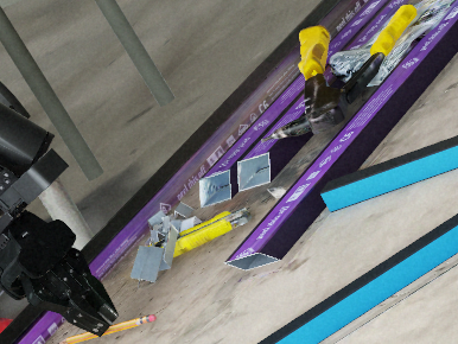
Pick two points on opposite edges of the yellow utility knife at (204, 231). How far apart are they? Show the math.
Physical span ≈ 9.4 cm
Endpoints: (175, 245), (249, 211)
Span in the image = √((249 − 175)² + (245 − 211)²) = 81 px
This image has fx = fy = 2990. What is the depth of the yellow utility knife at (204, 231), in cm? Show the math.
Depth = focal length × physical span ÷ span in the image = 2990 × 9.4 ÷ 81 = 347.0 cm
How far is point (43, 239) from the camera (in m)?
3.205
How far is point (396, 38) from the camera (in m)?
3.580
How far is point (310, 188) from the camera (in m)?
3.258
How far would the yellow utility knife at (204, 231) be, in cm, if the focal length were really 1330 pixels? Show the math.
Depth = focal length × physical span ÷ span in the image = 1330 × 9.4 ÷ 81 = 154.3 cm
